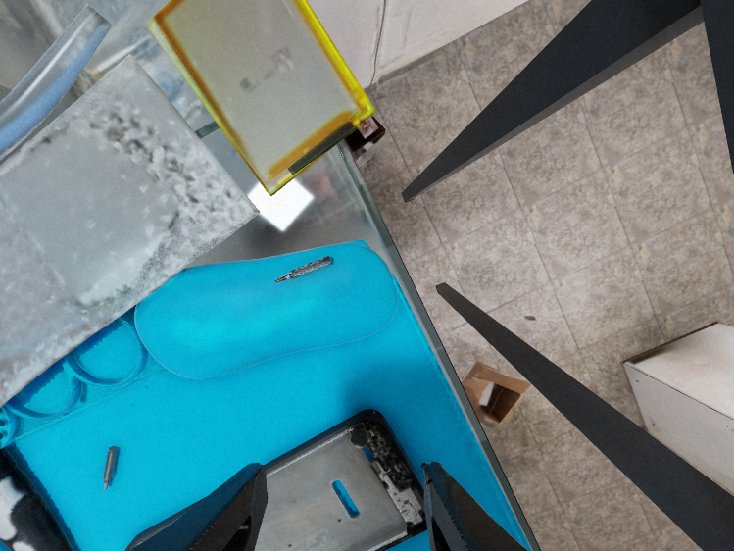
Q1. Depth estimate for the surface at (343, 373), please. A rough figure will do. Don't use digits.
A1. Sixteen centimetres

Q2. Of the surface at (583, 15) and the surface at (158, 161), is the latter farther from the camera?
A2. No

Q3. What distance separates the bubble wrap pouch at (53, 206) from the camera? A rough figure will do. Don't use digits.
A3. Fourteen centimetres

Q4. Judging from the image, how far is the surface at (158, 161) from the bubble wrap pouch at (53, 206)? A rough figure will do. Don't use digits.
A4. Six centimetres

